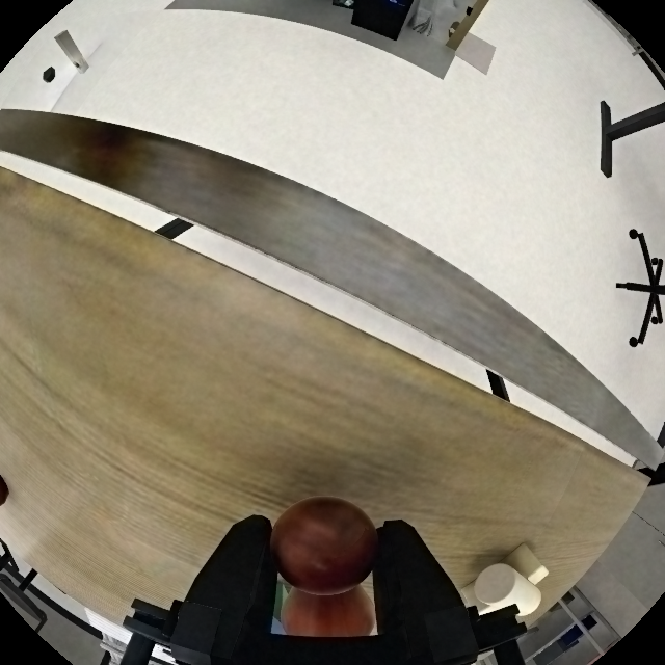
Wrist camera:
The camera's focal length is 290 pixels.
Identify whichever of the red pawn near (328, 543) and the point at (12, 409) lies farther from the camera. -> the point at (12, 409)
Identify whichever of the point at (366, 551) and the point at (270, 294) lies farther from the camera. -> the point at (270, 294)
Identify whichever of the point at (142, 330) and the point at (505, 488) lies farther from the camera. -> the point at (505, 488)
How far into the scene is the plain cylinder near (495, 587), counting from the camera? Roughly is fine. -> 11 centimeters
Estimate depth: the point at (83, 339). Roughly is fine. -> 10 centimeters
